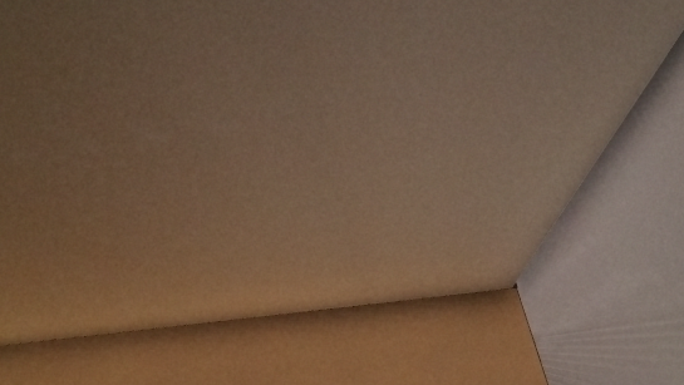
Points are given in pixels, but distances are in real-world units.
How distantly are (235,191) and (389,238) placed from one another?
0.99 inches

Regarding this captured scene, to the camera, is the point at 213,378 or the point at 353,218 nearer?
the point at 353,218

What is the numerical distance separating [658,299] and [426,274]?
39 millimetres

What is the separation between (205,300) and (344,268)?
33mm

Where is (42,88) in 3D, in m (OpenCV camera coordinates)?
(-0.025, -0.009, 0.031)

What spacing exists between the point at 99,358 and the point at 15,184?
0.224 feet

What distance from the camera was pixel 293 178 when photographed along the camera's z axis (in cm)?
4.1

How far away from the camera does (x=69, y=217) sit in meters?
0.047

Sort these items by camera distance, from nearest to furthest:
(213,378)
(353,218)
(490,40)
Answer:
(490,40) < (353,218) < (213,378)

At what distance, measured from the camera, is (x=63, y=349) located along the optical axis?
9.3 cm

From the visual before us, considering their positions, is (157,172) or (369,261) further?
(369,261)

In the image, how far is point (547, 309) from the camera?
0.203 ft

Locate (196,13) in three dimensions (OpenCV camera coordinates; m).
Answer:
(-0.010, -0.013, 0.026)

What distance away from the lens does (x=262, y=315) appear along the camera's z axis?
0.086 metres

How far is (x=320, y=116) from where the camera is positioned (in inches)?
1.32

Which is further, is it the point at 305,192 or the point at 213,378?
the point at 213,378

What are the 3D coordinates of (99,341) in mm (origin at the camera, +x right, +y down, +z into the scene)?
(-62, 39, 92)

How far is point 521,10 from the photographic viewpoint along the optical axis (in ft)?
0.082

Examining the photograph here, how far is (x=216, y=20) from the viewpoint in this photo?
0.086 feet

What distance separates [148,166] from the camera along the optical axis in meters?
0.039

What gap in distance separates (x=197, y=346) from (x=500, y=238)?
0.248 ft

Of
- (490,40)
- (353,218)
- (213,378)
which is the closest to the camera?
(490,40)
